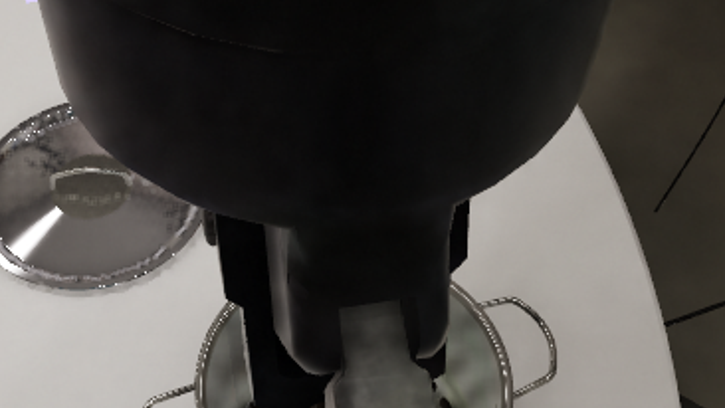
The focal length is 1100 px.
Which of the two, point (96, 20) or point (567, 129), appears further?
point (567, 129)

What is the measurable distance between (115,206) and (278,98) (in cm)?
34.5

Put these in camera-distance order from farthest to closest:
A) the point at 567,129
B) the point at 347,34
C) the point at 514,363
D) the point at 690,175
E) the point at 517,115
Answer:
1. the point at 690,175
2. the point at 567,129
3. the point at 514,363
4. the point at 517,115
5. the point at 347,34

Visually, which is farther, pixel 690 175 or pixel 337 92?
pixel 690 175

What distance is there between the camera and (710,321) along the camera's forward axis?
4.183 ft

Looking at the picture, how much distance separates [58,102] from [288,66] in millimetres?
397

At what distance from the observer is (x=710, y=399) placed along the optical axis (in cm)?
121.7

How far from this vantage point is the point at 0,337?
1.351 ft

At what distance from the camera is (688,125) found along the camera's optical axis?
145.0 centimetres

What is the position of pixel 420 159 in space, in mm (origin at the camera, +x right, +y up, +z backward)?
(6, 5, -122)

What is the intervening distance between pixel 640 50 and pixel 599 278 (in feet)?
3.79

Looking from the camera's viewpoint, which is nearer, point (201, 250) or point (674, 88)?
point (201, 250)

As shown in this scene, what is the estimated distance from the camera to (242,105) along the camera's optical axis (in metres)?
0.11

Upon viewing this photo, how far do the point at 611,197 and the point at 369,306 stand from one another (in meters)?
0.33

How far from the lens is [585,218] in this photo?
454mm

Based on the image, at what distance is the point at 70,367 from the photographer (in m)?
0.41

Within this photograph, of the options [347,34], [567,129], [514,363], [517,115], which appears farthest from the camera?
[567,129]

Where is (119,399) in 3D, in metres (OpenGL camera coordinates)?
(-0.089, -0.072, -0.399)

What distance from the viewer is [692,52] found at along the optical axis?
5.015 ft

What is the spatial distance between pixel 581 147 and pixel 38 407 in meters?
0.25

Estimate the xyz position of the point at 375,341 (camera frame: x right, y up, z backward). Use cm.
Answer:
(0.2, -1.8, -14.6)

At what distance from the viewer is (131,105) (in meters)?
0.12

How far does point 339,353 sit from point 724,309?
1220 millimetres
